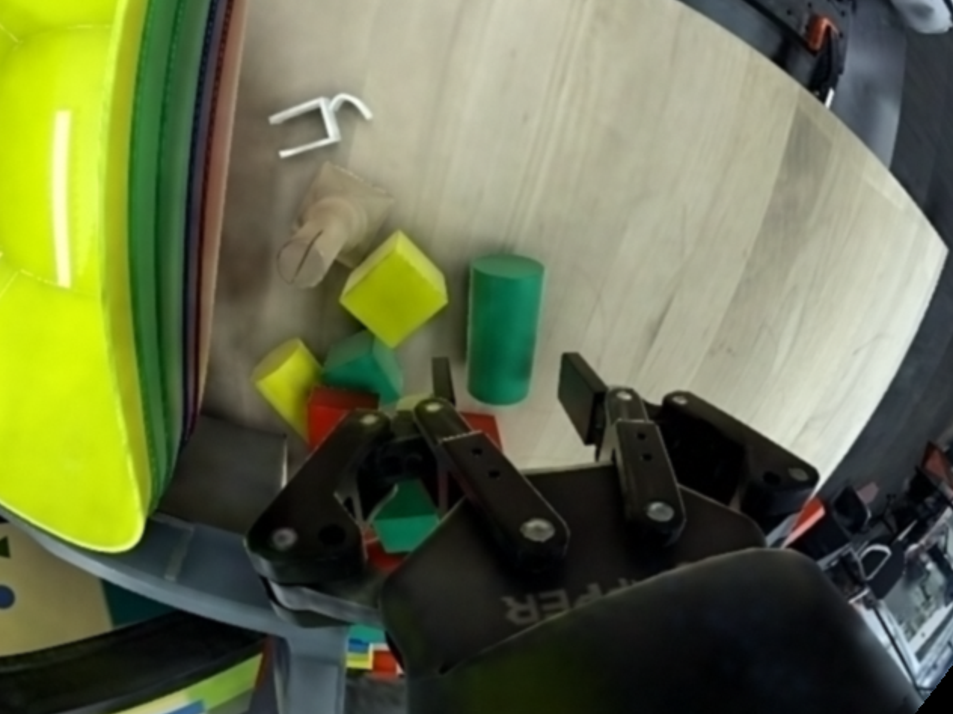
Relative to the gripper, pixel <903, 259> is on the right.
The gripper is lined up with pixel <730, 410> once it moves 172 mm right and 60 mm down.
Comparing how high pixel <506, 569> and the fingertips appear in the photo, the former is lower.
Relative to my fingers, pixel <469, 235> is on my left.
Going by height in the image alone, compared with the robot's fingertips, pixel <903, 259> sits higher.
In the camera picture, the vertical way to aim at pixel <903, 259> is up.
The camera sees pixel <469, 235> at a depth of 176 mm.
